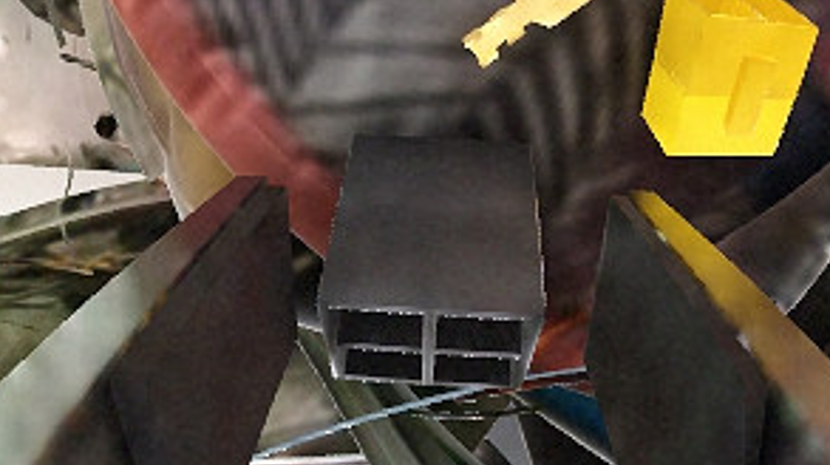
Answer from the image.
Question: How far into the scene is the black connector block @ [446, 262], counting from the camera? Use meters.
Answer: Its depth is about 0.075 m.

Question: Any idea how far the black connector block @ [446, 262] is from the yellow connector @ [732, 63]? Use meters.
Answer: Just about 0.046 m.

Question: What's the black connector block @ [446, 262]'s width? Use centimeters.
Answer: Roughly 2.8 cm.

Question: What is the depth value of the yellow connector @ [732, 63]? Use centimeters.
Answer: It's roughly 6.7 cm from the lens.

